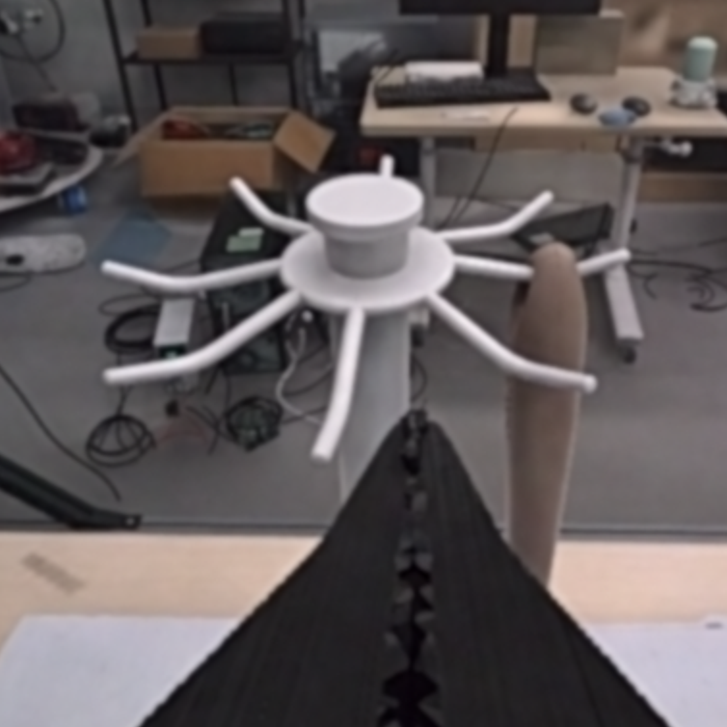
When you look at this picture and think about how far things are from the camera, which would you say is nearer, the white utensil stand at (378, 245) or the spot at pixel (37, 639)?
white utensil stand at (378, 245)
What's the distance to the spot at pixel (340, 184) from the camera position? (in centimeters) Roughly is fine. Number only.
15
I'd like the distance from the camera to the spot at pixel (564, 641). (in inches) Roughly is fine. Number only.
2
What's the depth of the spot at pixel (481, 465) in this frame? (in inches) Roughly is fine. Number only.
61
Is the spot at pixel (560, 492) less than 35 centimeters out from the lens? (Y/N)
Y
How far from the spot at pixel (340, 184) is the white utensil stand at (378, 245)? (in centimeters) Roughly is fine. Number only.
2
